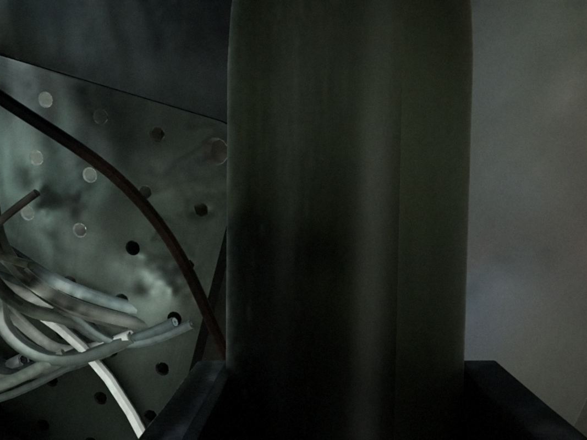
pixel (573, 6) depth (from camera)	7 inches.
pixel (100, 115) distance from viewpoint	8 inches.
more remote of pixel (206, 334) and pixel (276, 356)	Pixel (206, 334).
